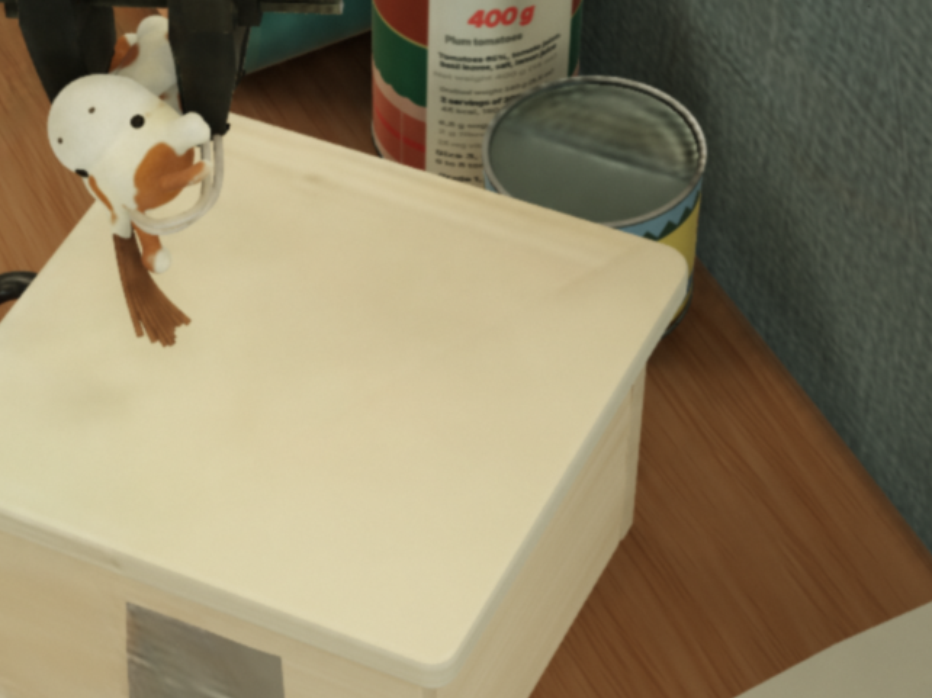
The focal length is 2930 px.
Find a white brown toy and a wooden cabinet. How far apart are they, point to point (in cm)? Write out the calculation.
White brown toy: pixel (150, 155), depth ≈ 69.0 cm
Wooden cabinet: pixel (260, 626), depth ≈ 68.4 cm
Gap in the image plane ≈ 11.4 cm
Depth gap = 69.0 - 68.4 = 0.6 cm
Total distance = √(gap in the image plane² + depth gap²) = √(11.4² + 0.6²) = 11.4 cm
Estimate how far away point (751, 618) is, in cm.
79.1
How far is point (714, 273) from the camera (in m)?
0.92
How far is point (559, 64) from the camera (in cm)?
87.0
